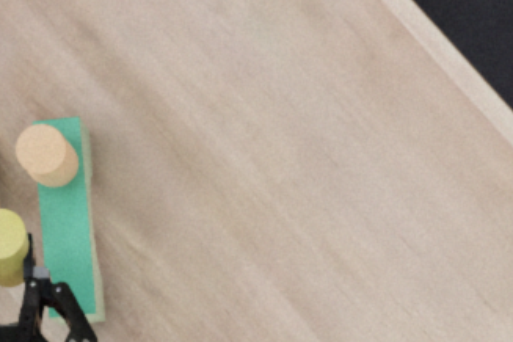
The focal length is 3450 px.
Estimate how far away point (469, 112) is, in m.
2.676
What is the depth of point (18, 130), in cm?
271.1
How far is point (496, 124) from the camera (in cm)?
267.3
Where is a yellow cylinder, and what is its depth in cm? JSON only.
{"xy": [7, 236], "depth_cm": 249.4}
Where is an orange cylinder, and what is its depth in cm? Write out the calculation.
Pixel: (44, 140)
Edge pixels: (29, 174), (64, 138)
Apparent size = √((64 - 29)² + (174 - 138)²) = 50 px
Physical size ≈ 3.7 cm
Depth = focal length × physical size / apparent size = 3450 × 3.7 / 50 = 255.3 cm
